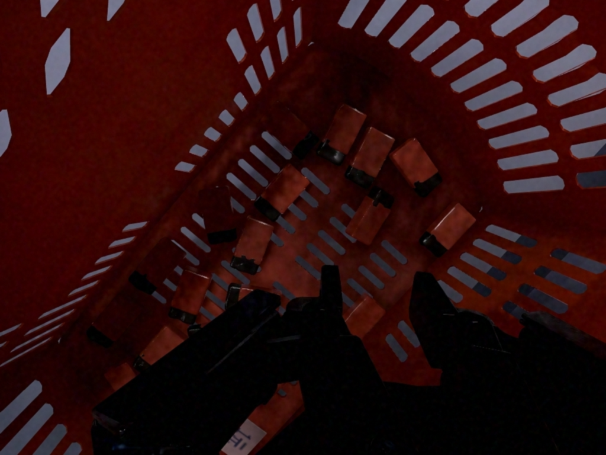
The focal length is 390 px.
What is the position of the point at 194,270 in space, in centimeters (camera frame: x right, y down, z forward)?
(-8.4, 3.3, 30.6)

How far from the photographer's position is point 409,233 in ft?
1.057

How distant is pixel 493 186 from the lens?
11.80 inches

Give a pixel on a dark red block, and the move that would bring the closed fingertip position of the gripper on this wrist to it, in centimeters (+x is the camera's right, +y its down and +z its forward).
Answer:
[297, 135], offset (-3.4, -9.5, 12.3)

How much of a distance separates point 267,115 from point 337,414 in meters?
0.243

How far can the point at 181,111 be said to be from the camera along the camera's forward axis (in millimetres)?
203

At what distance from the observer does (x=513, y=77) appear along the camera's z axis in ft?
0.709

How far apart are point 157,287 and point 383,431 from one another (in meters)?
0.268

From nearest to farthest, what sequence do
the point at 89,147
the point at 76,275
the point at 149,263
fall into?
the point at 89,147, the point at 76,275, the point at 149,263

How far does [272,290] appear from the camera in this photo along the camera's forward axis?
31.4cm

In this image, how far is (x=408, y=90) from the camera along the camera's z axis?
11.80 inches

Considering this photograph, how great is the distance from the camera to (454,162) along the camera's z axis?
31.6 cm

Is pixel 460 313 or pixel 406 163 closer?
pixel 460 313

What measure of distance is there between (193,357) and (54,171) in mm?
105

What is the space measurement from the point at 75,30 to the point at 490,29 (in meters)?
0.190

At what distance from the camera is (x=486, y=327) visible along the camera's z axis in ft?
0.383

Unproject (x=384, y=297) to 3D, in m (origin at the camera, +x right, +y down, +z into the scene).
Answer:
(0.068, 0.059, 0.329)

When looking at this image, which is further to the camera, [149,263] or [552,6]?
[149,263]
